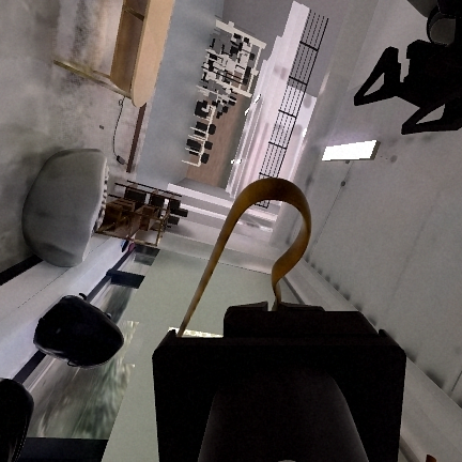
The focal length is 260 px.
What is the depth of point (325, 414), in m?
0.079
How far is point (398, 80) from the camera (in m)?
0.379
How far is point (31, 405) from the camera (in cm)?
86.5
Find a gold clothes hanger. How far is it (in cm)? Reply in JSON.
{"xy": [281, 268], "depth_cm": 14.8}
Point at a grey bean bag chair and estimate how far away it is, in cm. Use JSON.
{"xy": [68, 188], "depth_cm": 166.6}
